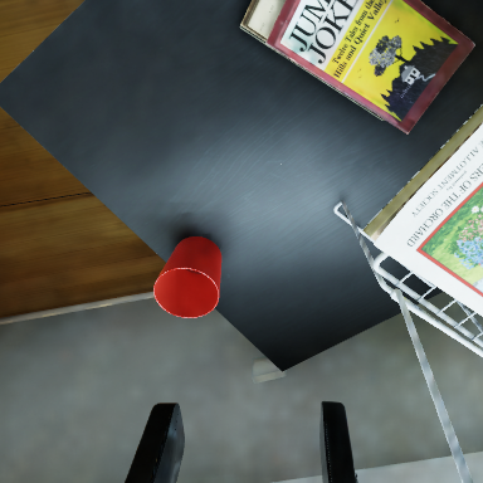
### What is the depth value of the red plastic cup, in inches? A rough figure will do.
17

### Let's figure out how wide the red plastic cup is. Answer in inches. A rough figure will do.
3

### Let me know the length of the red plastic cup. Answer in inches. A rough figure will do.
4

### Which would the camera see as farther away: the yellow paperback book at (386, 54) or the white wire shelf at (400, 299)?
yellow paperback book

